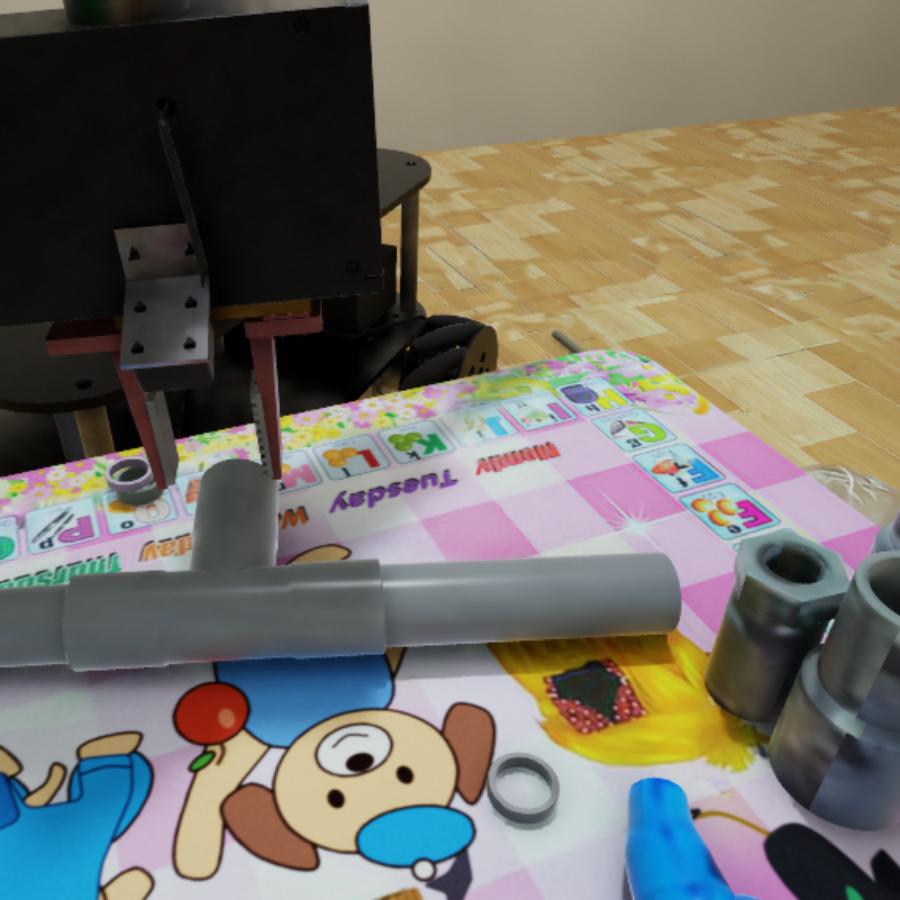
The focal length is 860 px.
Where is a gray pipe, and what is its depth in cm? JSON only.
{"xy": [496, 602], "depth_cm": 32.9}
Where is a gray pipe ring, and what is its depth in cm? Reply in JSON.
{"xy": [522, 761], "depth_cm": 30.2}
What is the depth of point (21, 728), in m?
0.324
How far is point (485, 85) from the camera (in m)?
1.962
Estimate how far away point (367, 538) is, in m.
0.407
